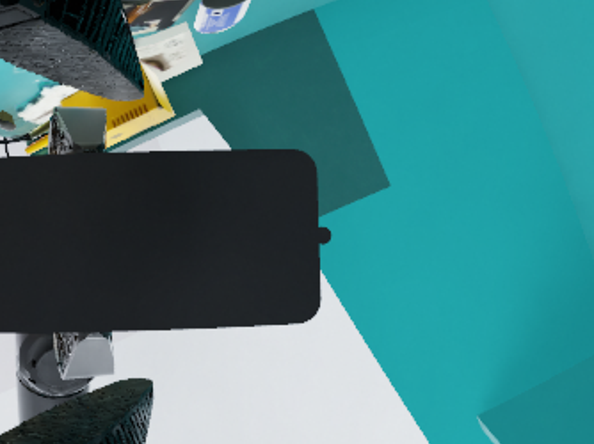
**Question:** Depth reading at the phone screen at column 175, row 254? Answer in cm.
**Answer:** 22.8

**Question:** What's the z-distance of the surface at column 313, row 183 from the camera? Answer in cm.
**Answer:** 23.7

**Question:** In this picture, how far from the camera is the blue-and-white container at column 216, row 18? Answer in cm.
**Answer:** 44.1

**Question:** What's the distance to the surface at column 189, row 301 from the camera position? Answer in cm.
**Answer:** 22.8

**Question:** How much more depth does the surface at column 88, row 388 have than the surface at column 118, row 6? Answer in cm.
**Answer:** 36.3

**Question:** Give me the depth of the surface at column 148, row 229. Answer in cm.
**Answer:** 22.6

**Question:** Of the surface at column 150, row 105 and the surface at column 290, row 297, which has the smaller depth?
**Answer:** surface at column 290, row 297

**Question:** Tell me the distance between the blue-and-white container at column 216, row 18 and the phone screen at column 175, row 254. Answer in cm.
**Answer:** 27.6

